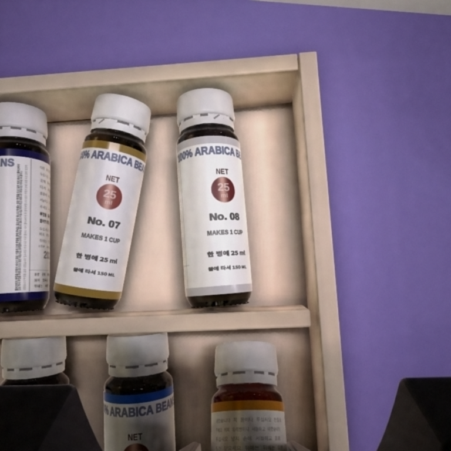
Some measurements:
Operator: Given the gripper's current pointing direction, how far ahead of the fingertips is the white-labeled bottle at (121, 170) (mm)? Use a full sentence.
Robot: Only counting the approach direction, the white-labeled bottle at (121, 170) is forward of the fingertip plane by 41 millimetres.
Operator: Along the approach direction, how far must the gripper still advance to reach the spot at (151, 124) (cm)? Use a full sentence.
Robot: To be level with the spot at (151, 124), the gripper must still advance 7.2 centimetres.
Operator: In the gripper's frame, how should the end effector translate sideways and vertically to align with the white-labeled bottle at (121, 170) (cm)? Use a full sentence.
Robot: Aligning the claw with the white-labeled bottle at (121, 170) in the gripper's own frame takes 4.4 centimetres left and 9.0 centimetres up.
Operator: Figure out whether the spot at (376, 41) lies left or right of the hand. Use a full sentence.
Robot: To grasp the spot at (376, 41), the jaws have to slide right.
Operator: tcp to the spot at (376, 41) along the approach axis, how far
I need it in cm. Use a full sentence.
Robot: Measured along the approach axis, the fingertips are short of the spot at (376, 41) by 8.5 centimetres.
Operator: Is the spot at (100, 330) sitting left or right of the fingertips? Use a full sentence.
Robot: Relative to my fingers, the spot at (100, 330) is on my left.
